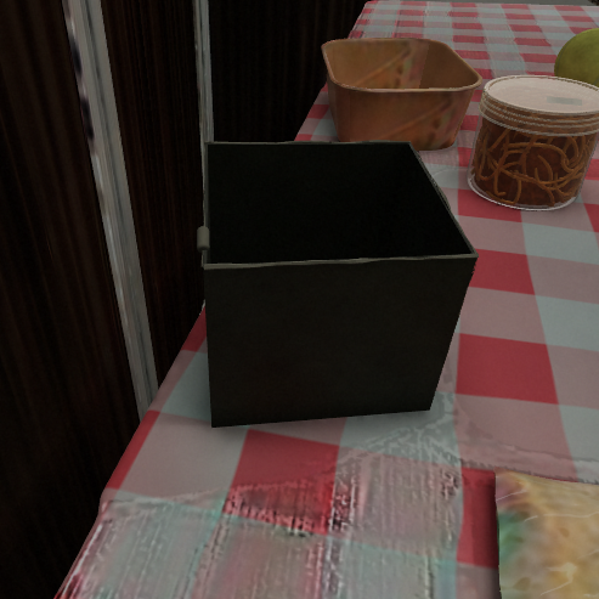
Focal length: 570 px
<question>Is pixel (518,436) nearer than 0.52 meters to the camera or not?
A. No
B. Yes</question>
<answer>B</answer>
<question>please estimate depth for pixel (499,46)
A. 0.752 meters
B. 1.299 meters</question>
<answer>A</answer>
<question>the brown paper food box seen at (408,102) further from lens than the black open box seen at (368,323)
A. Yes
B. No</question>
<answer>A</answer>
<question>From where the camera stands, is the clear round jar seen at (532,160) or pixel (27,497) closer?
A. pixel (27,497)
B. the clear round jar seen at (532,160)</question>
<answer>B</answer>
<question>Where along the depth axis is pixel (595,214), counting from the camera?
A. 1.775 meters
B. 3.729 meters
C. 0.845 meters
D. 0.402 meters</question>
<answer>D</answer>
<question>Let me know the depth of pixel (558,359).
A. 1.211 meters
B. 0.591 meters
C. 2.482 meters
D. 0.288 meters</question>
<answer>D</answer>
